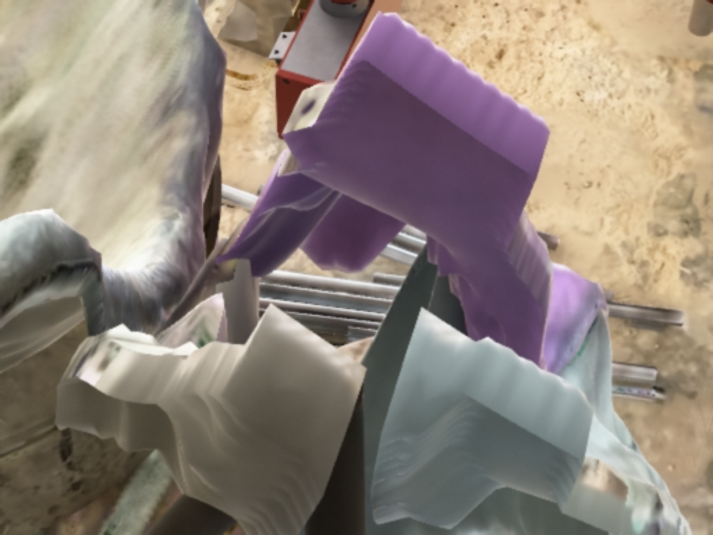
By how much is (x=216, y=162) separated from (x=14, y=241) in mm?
313

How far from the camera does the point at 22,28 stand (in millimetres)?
1127

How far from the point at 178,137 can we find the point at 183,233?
65 mm

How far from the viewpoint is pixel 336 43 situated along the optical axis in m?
1.498

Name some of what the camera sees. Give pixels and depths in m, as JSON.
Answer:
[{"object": "metal rod", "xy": [340, 301], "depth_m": 1.628}]

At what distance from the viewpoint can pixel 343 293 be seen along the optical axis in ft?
5.386

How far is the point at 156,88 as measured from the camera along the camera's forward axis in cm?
108.2

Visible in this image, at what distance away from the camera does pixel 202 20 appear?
1.100 metres

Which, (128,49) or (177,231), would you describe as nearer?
(177,231)

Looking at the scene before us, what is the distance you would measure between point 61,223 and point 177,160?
0.692ft

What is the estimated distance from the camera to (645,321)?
163.5 cm

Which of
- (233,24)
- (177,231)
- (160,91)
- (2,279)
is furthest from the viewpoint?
(233,24)

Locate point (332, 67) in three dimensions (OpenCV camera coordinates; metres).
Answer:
(-0.017, -0.140, 1.486)

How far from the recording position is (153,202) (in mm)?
1038

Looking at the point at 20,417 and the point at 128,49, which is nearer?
the point at 20,417

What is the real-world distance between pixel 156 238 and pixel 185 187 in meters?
0.049

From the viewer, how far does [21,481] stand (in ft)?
3.453

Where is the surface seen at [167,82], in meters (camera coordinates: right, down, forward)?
(-0.096, -0.094, 1.082)
